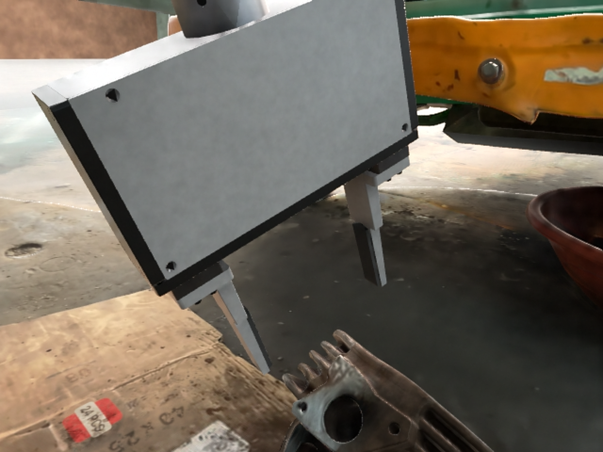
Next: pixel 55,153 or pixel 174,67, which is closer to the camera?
pixel 174,67
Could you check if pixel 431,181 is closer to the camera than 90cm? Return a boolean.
false
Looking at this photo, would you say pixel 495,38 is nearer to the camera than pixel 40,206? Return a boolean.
true
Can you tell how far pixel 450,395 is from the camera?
approx. 54.0cm
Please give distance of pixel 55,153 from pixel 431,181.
approx. 142.8cm
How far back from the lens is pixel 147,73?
approx. 15.8cm
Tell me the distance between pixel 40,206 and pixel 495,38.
approx. 100.4cm
